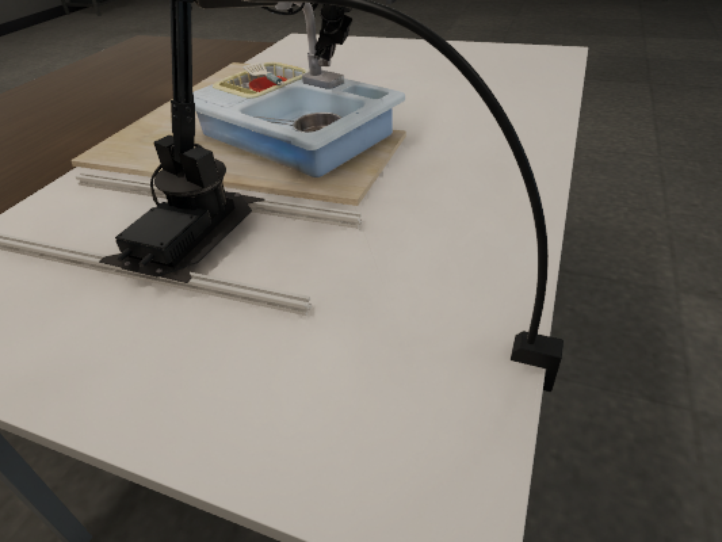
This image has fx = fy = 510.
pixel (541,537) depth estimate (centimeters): 114
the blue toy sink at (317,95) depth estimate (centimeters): 105
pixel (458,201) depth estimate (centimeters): 87
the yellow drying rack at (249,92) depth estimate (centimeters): 105
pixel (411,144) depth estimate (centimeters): 104
